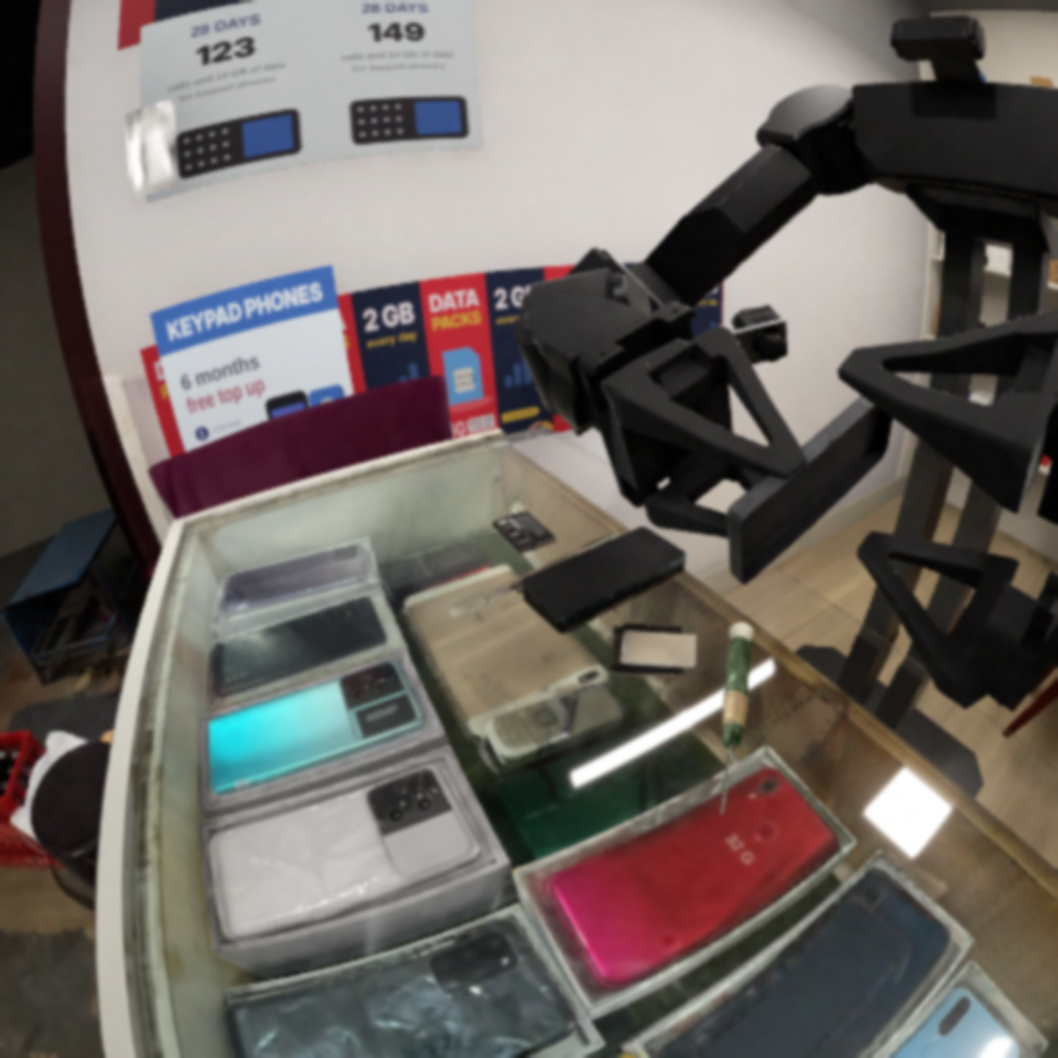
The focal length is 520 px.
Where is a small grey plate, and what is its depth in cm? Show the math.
Pixel: (633, 656)
Endpoints: (611, 649), (696, 649)
Span in the image = 696 - 611 = 85 px
Physical span ~ 5.1 cm
Depth = focal length * physical span / span in the image = 520 * 5.1 / 85 = 31.2 cm
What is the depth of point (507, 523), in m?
0.433
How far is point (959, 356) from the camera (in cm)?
10.9
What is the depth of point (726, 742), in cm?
22.4
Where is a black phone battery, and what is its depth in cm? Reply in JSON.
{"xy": [530, 530], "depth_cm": 42.1}
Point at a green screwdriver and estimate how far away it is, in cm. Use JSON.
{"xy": [740, 672], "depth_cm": 25.7}
